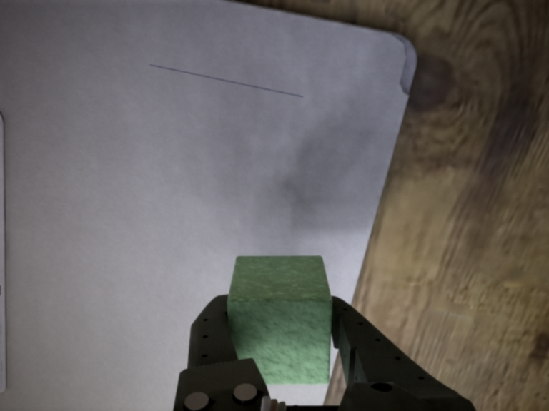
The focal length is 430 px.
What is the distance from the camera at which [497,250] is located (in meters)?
0.227

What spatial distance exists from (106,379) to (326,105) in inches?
7.47

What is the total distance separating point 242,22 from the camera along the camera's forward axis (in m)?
0.180

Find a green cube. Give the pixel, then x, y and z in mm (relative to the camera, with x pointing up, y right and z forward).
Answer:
(284, 327), at (-40, 3, 140)

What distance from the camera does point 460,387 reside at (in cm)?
25.7

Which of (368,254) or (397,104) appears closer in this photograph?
(397,104)

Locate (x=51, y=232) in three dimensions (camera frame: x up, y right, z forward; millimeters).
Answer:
(-14, -110, 212)

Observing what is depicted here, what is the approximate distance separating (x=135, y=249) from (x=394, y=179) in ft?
0.438

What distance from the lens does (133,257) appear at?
216mm

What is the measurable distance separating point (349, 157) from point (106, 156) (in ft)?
0.367

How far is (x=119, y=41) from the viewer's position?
18.3cm

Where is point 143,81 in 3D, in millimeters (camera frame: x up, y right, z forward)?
(54, -57, 188)

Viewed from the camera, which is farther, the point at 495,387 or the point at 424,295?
the point at 495,387

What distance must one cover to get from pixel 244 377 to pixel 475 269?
0.582 feet

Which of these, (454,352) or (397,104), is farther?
(454,352)

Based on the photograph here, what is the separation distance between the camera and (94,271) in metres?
0.219

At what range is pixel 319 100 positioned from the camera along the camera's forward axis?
190mm

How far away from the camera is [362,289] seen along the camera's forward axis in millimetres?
235
